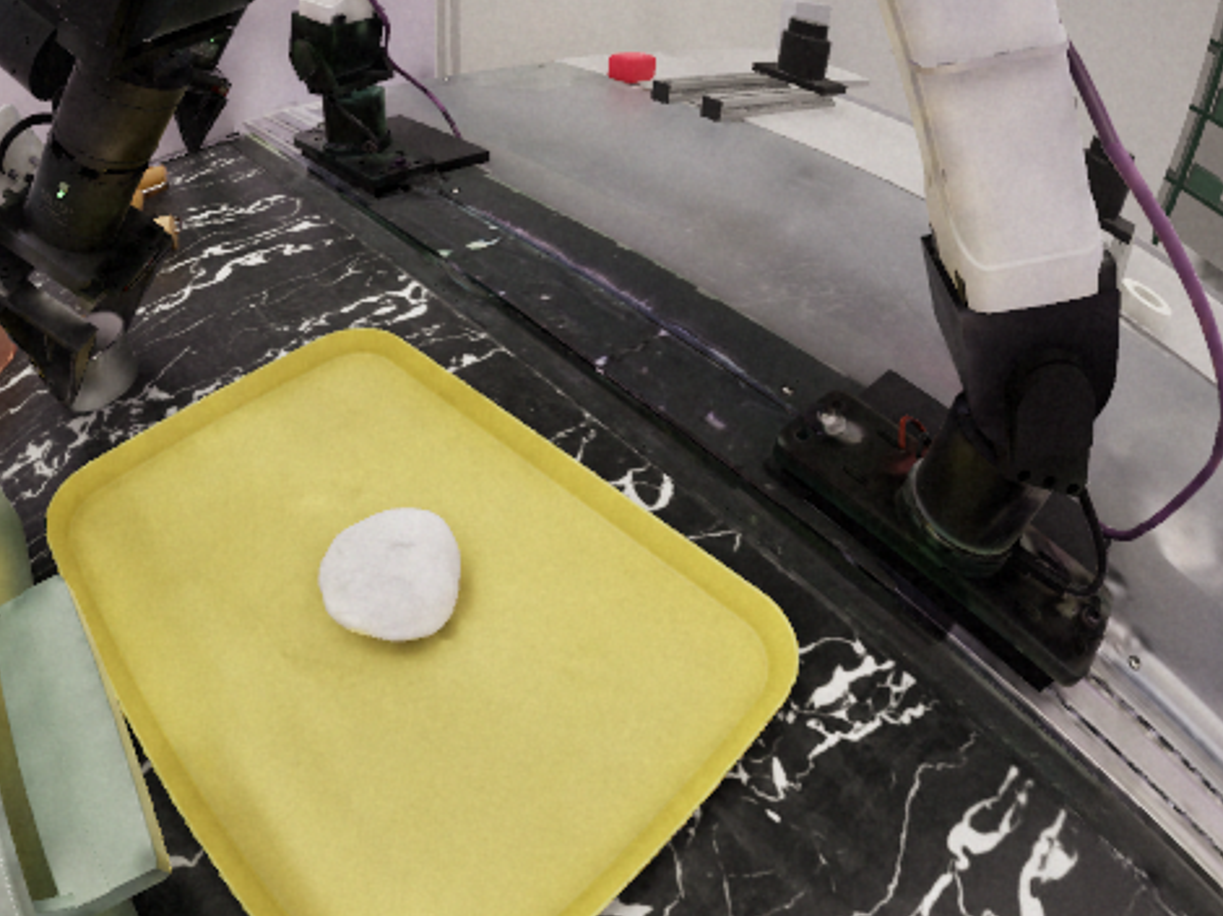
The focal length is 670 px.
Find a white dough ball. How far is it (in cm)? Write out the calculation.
Position in the image: (394, 552)
Edge pixels: (320, 573), (459, 573)
Apparent size = 459 - 320 = 139 px
True size ≈ 5.6 cm
Depth = focal length · true size / apparent size = 670 · 5.6 / 139 = 27.0 cm
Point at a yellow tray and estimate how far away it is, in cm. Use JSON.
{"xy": [539, 675], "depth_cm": 24.5}
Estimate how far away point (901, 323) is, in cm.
44.5
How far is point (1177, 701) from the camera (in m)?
0.218
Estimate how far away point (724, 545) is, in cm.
29.6
